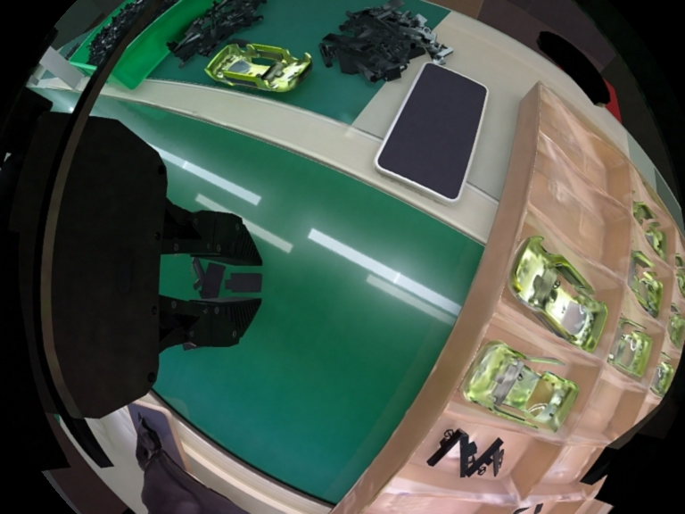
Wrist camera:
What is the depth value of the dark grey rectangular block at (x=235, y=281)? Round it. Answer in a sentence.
It's about 20 cm away.
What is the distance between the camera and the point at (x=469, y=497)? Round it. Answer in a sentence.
The camera is 13 cm from the point at (x=469, y=497).
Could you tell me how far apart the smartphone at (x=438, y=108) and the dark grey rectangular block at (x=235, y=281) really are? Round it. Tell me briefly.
approx 24 cm
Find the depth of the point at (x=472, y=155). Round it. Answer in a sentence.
I'd say 19 cm.
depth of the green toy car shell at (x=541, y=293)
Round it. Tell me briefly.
Roughly 17 cm.
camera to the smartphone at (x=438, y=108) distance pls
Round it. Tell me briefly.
Somewhere near 20 cm.
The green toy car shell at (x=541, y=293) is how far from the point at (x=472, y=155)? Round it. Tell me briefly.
About 13 cm.
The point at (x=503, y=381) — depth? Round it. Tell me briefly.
Looks like 16 cm.
